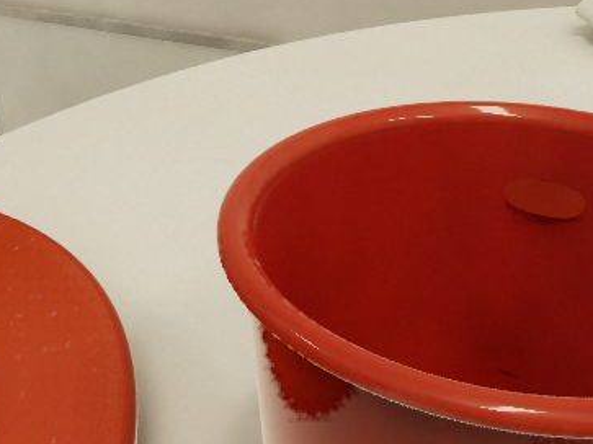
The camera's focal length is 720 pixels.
1. How far from the red mug at pixel (436, 320) is point (335, 438)? (in cm) Answer in JSON.
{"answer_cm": 8.3}
2. Which of point (370, 133) and the red mug at pixel (436, 320) is the camera farther from? Answer in JSON.
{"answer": "red mug at pixel (436, 320)"}
3. How far is it from point (312, 206) over to point (588, 185)? (in cm) Answer in JSON.
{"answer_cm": 5.6}
4. Estimate the camera's range to point (312, 206). (in cm) Answer in JSON.
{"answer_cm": 14.6}
5. Depth estimate for point (432, 13), please. (in cm) Answer in JSON.
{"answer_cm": 86.3}
6. In terms of depth, which comes first from the camera: point (588, 185) or point (288, 7)? Answer in JSON.
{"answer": "point (588, 185)"}
